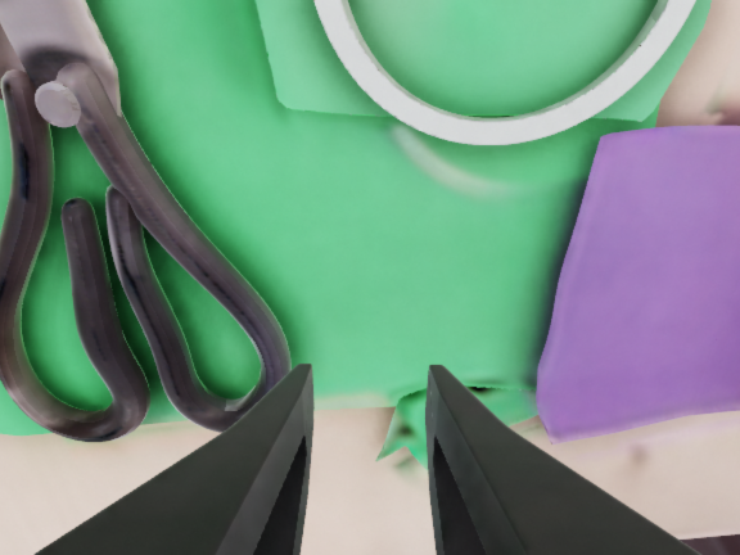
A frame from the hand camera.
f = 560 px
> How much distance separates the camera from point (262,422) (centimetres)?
Approximately 8.2 cm.
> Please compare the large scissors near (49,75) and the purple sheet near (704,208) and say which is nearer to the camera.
Closer: the large scissors
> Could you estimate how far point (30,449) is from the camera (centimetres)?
The depth is 20.9 cm.
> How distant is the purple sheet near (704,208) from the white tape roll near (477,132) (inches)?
Somewhere around 2.9 in.
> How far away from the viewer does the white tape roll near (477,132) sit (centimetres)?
Close to 13.1 cm.
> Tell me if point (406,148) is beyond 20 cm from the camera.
nope
